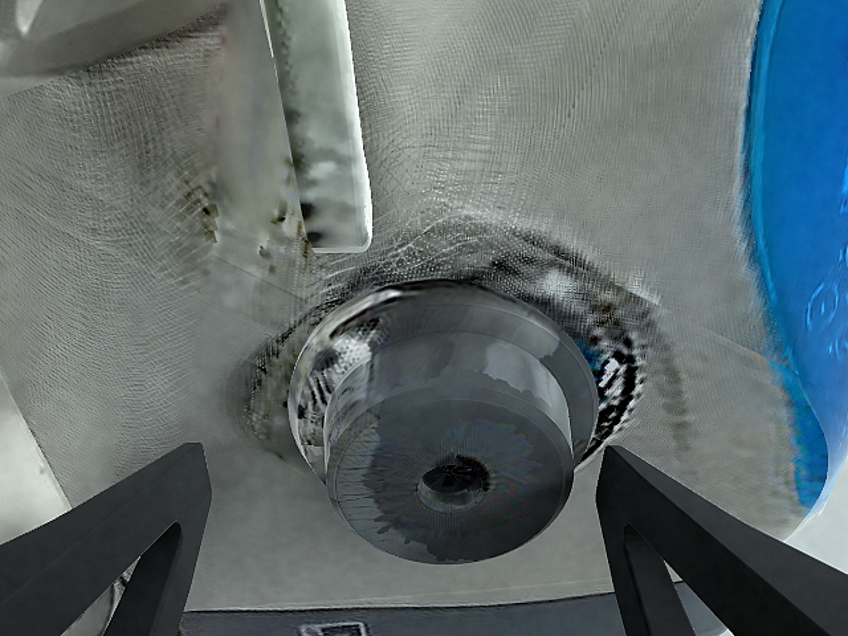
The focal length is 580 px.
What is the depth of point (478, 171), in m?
0.102
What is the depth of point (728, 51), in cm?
8.9
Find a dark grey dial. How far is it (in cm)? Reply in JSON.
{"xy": [399, 453], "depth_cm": 10.3}
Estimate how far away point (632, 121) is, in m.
0.095
